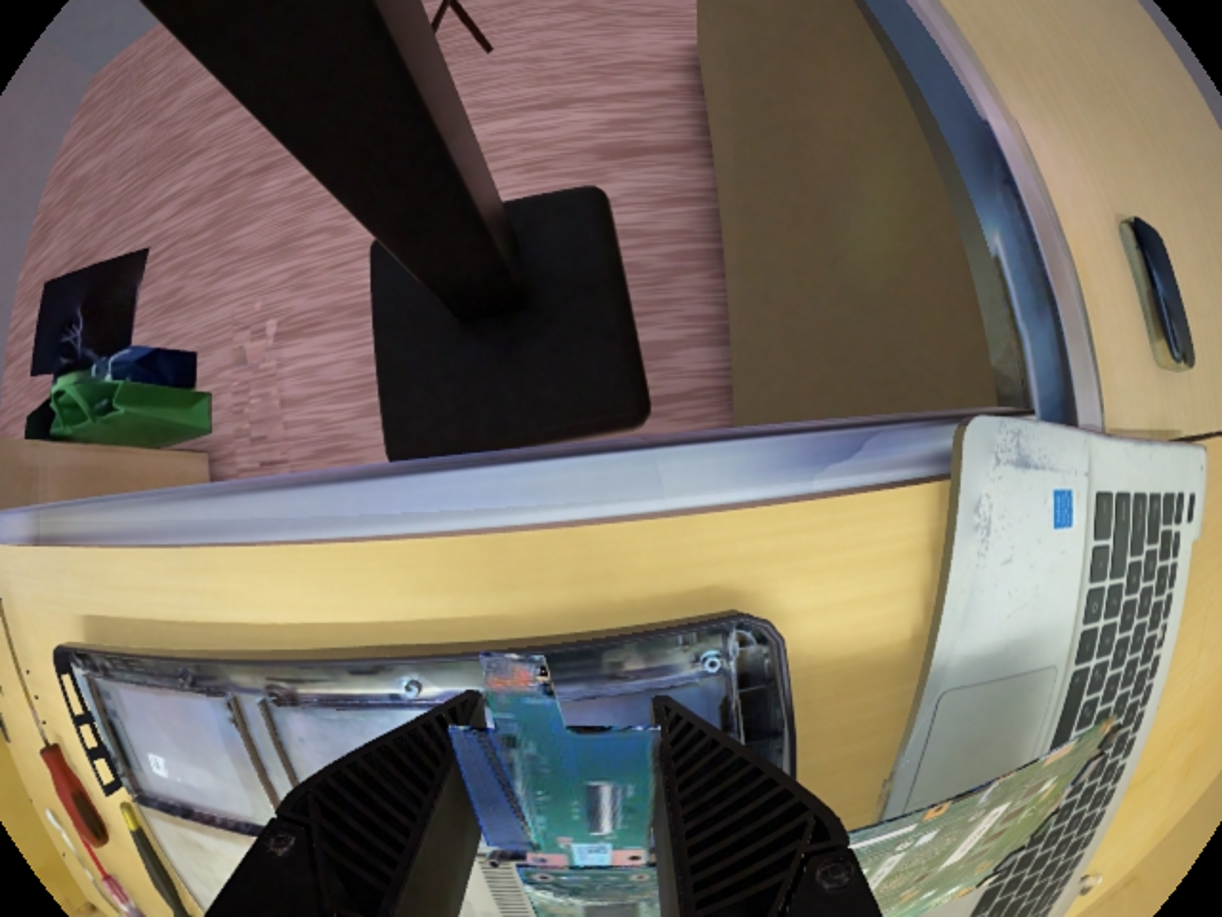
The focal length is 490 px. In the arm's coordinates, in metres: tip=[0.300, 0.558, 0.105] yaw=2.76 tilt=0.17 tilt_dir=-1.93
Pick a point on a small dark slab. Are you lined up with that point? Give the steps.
Small dark slab: at (1148, 323)
Going straight down, the gripper lands at: (582, 658)
Offset right in the picture ~ 0.311 m
Offset up in the picture ~ 0.137 m
Picture right, in the arm's axes = (cos(yaw), sin(yaw)) = (cos(2.76), sin(2.76)) = (-0.928, 0.372)
Picture up, in the arm's axes = (-sin(yaw), cos(yaw)) = (-0.372, -0.928)
Move = offset right * picture right + offset up * picture up = 0.311 * (-0.928, 0.372) + 0.137 * (-0.372, -0.928) = (-0.340, -0.011) m
Target = tip + move = (0.300, 0.558) + (-0.340, -0.011) = (-0.040, 0.547) m
Length of the move = sqrt((-0.340)**2 + (-0.011)**2) = 0.340 m
Lined up (within 0.02 m)? 0.340 >= 0.02, so no
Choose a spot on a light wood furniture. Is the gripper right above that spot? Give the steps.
Light wood furniture: at (1022, 329)
Going straight down, the gripper lands at: (582, 658)
Offset right in the picture ~ 0.220 m
Offset up in the picture ~ 0.128 m
Picture right, in the arm's axes = (cos(yaw), sin(yaw)) = (cos(2.76), sin(2.76)) = (-0.928, 0.372)
Picture up, in the arm's axes = (-sin(yaw), cos(yaw)) = (-0.372, -0.928)
Move = offset right * picture right + offset up * picture up = 0.220 * (-0.928, 0.372) + 0.128 * (-0.372, -0.928) = (-0.252, -0.037) m
Target = tip + move = (0.300, 0.558) + (-0.252, -0.037) = (0.048, 0.521) m
Length of the move = sqrt((-0.252)**2 + (-0.037)**2) = 0.255 m
Lined up (within 0.02 m)? 0.255 >= 0.02, so no
